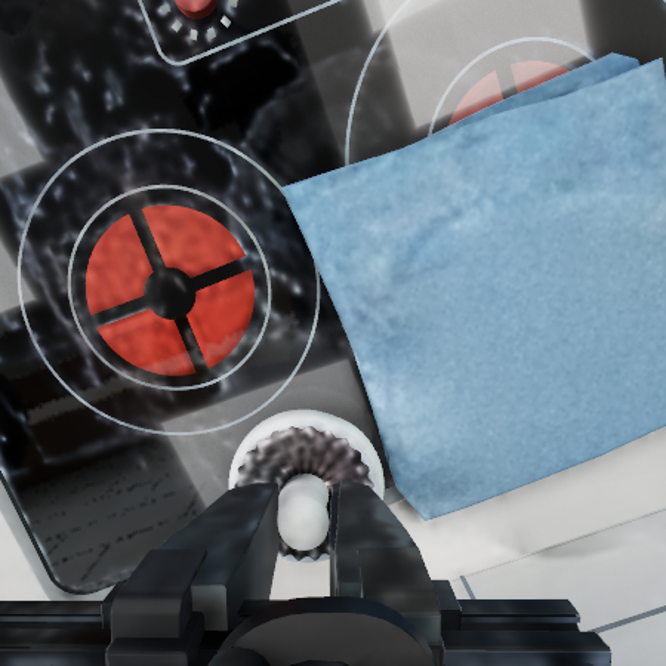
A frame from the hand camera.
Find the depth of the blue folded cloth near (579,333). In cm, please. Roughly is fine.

About 13 centimeters.

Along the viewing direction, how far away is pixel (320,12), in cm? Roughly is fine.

Approximately 13 centimeters.

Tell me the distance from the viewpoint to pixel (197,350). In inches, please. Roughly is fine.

About 5 inches from the camera.

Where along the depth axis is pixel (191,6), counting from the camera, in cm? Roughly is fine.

12 centimeters or so.

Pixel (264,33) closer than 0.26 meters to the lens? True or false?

True.

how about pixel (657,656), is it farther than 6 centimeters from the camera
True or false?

True.

